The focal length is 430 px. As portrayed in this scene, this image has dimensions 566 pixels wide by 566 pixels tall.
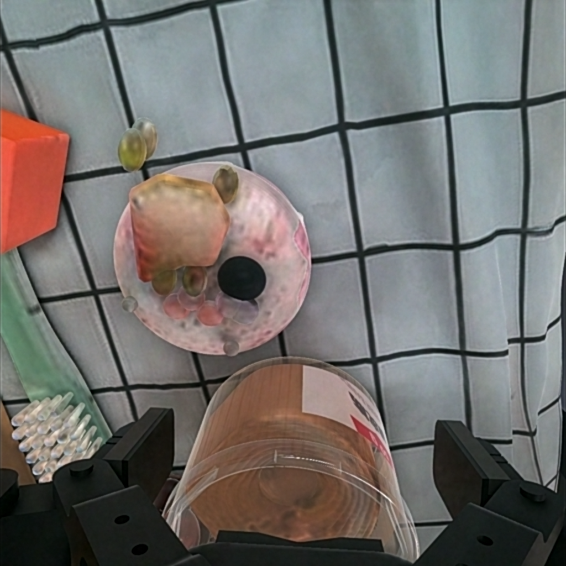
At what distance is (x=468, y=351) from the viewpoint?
0.18 meters

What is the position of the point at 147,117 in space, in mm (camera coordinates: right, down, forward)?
(-50, -61, 160)

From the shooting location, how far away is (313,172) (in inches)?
6.47

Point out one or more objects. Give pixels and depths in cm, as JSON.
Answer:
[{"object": "round pink toy", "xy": [198, 242], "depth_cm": 12.3}]

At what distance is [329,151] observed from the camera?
0.530ft

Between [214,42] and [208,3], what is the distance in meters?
0.01

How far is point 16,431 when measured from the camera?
0.19 m

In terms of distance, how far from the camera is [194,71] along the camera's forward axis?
156 millimetres

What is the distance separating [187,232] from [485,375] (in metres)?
0.14

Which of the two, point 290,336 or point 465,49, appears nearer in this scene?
point 465,49

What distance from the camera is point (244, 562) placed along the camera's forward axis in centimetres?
7.4

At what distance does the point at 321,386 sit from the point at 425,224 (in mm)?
74

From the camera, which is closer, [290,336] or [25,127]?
[25,127]

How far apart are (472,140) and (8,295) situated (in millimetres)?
193

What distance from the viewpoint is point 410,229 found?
16.8 centimetres

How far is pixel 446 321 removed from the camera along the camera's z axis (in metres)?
0.18

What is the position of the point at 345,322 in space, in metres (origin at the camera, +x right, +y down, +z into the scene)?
(0.027, 0.017, 0.184)
